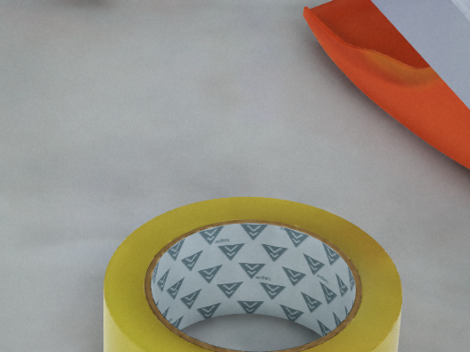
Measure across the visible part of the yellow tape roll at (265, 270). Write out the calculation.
Physical span ≈ 10.9 cm
Edges: (103, 312), (401, 312)
Span in the image = 401 - 103 = 298 px
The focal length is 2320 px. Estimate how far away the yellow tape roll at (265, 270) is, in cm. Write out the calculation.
Depth = focal length * physical span / span in the image = 2320 * 10.9 / 298 = 84.9 cm
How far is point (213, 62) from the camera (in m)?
1.062
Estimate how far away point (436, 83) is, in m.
0.998
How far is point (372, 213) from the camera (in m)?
0.977
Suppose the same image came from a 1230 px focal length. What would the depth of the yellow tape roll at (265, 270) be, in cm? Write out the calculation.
Depth = focal length * physical span / span in the image = 1230 * 10.9 / 298 = 45.0 cm
